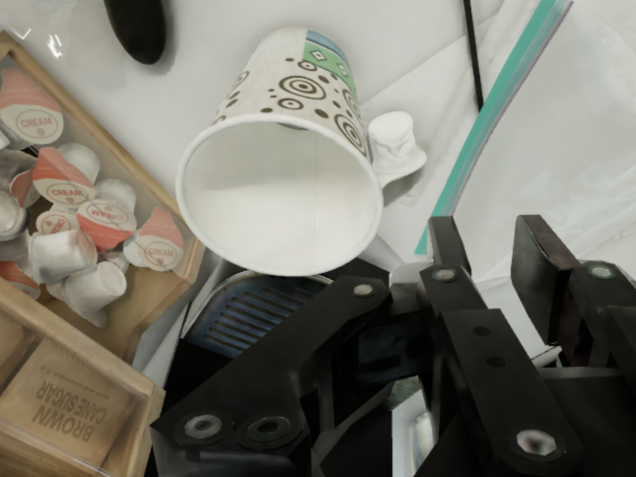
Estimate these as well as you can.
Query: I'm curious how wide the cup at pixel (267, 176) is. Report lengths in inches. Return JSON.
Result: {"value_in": 3.3}
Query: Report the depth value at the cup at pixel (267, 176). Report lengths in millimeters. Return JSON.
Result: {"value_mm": 310}
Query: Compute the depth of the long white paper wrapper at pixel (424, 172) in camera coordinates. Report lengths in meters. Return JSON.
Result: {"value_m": 0.365}
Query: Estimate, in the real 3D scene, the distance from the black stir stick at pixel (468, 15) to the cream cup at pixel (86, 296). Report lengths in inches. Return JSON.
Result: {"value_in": 11.3}
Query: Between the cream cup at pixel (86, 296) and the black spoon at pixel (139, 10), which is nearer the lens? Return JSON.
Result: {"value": "black spoon"}
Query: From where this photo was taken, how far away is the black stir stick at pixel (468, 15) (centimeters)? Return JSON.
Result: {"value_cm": 29.2}
